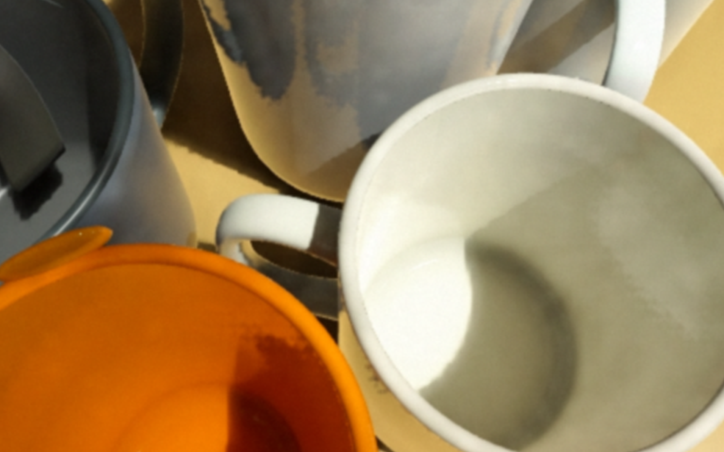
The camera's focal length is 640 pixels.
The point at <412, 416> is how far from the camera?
0.109 meters
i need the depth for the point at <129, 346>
0.157 meters
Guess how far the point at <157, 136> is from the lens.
0.152 meters
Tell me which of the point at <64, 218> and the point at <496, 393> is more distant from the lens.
the point at <496, 393>
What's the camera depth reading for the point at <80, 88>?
0.182 meters
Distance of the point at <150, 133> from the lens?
0.143 meters
